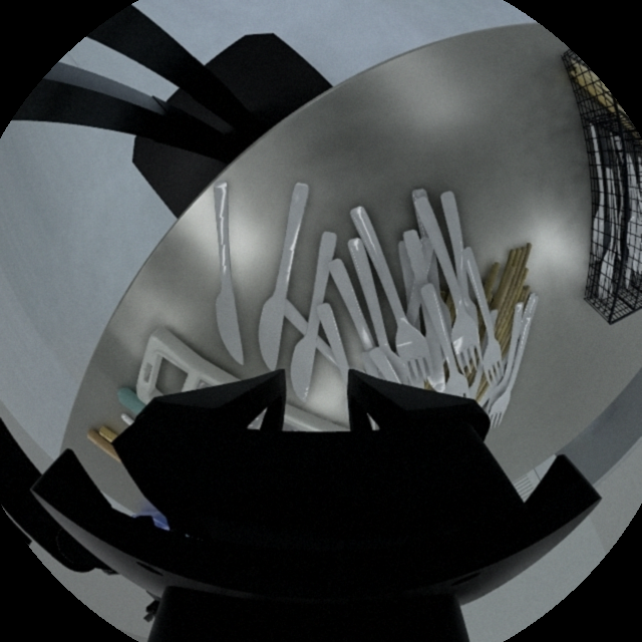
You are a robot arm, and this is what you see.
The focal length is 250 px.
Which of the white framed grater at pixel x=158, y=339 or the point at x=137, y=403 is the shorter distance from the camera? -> the white framed grater at pixel x=158, y=339
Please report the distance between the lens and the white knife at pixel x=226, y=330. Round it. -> around 21 centimeters
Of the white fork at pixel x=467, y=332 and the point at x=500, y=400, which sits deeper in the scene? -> the point at x=500, y=400
